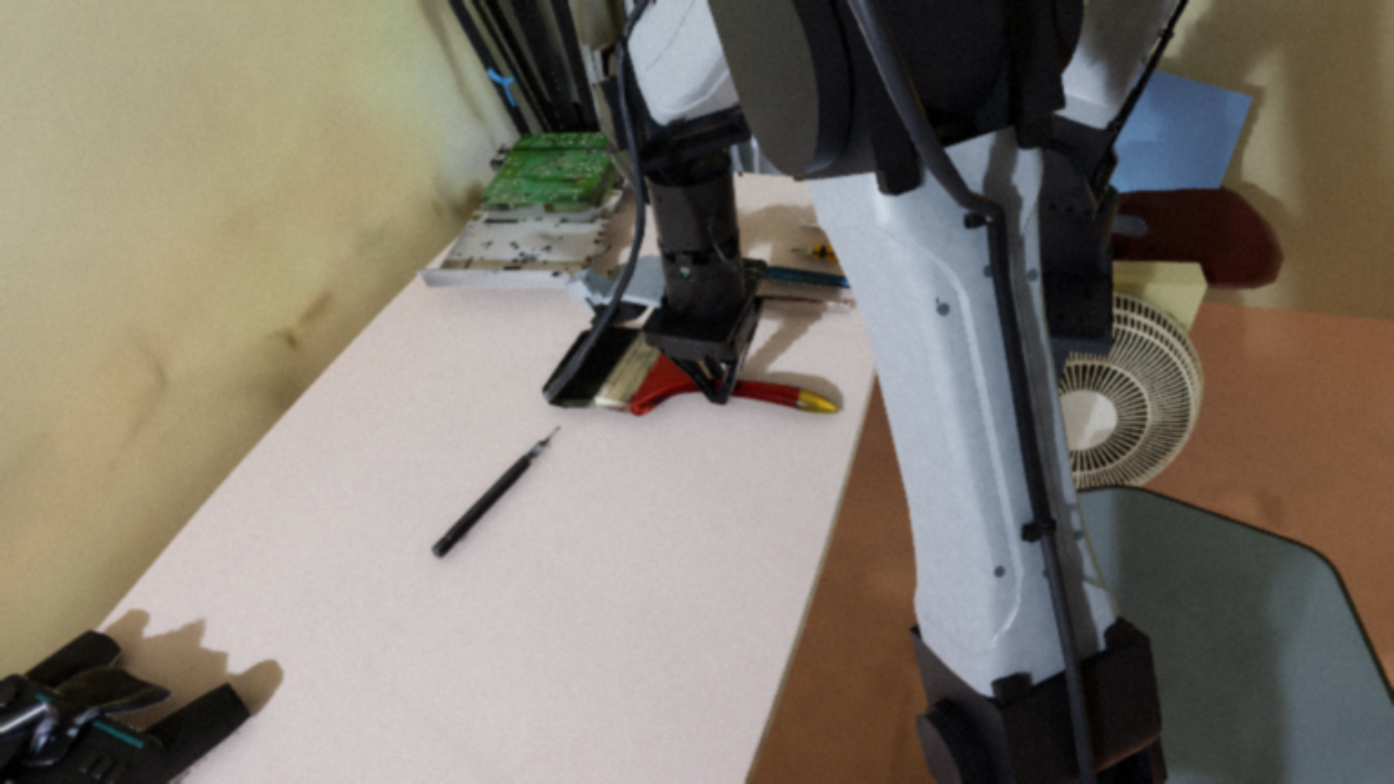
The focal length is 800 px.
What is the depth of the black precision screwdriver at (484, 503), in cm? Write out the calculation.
Actual size: about 14.0 cm
Endpoints: (435, 555), (559, 426)
Apparent size = sqrt((559 - 435)^2 + (555 - 426)^2) = 179 px
Depth = focal length * actual size / apparent size = 800 * 14.0 / 179 = 62.6 cm
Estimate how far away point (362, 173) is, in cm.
80.7
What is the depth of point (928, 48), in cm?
22.8
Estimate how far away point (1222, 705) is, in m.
0.636
